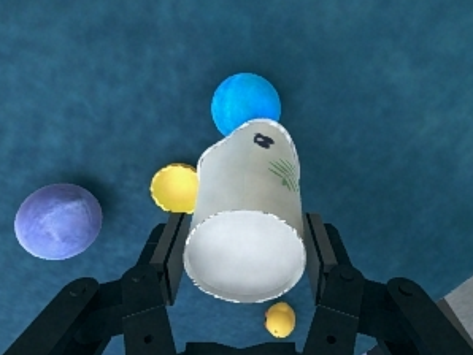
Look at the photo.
width (the white paper cup): 49 millimetres
the purple ball @ <75, 211> camera depth: 249 millimetres
object width the small yellow duck: 31 millimetres
depth to the small yellow duck: 330 millimetres
